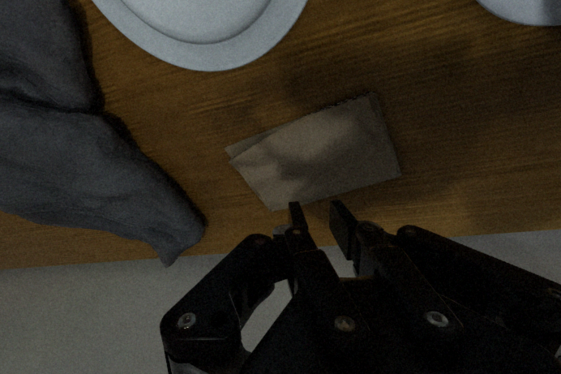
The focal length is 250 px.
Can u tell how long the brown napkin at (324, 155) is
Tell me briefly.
Best guess, 16.0 cm.

